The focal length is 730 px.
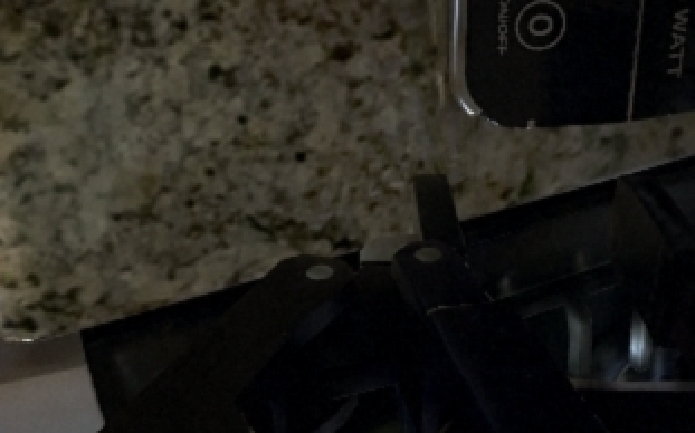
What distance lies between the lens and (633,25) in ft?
0.904

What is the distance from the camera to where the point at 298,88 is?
0.970 feet

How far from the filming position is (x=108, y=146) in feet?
0.896

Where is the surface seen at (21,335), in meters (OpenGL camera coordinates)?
(-0.126, -0.045, -0.286)

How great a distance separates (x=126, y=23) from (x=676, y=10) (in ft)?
0.684

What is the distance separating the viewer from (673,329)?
0.442 feet

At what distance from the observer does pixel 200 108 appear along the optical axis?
0.925 ft

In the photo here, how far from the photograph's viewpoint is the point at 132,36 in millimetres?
263

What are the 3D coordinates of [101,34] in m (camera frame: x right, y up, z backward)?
(-0.087, 0.065, -0.258)

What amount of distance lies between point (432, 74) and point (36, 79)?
16.0cm

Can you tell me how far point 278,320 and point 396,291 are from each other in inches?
0.99

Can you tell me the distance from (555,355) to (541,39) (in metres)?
0.237

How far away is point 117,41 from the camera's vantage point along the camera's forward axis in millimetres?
261

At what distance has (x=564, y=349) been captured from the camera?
1.475ft

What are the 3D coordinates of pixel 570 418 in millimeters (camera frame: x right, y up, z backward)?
(24, -22, -81)

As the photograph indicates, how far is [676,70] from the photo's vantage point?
0.291m
